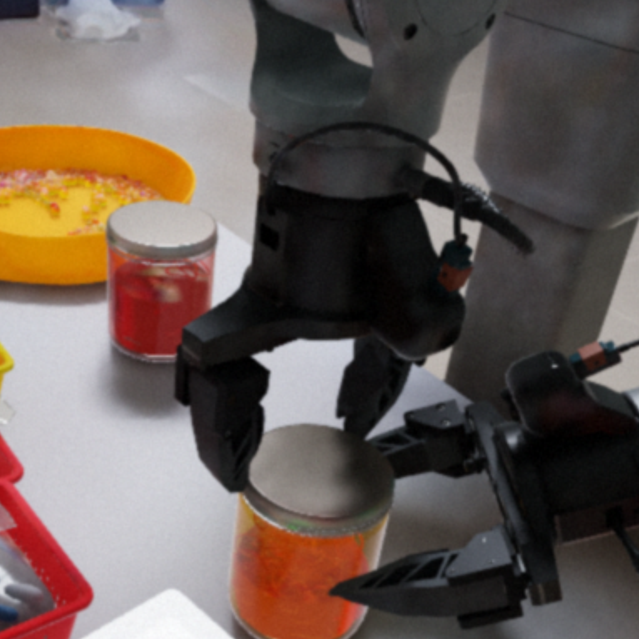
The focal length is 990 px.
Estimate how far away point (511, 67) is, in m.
0.754
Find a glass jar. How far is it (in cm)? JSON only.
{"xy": [179, 297], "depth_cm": 74.7}
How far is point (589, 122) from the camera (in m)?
0.725
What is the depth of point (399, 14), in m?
0.348
